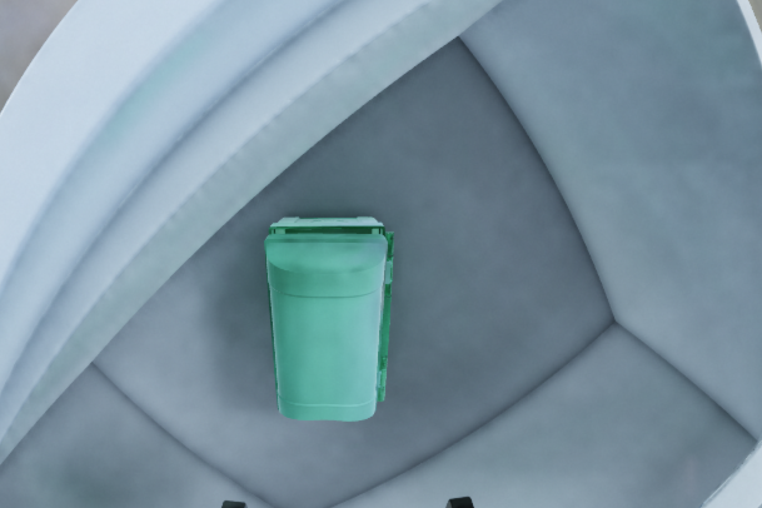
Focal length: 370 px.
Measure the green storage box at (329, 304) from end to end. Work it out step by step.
Physical span: about 13.4 cm
Endpoints: (329, 218), (329, 420)
Span in pixels = 420 - 218 = 202 px
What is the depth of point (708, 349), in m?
0.159
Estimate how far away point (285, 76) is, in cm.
5.5
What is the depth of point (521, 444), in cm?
29.7
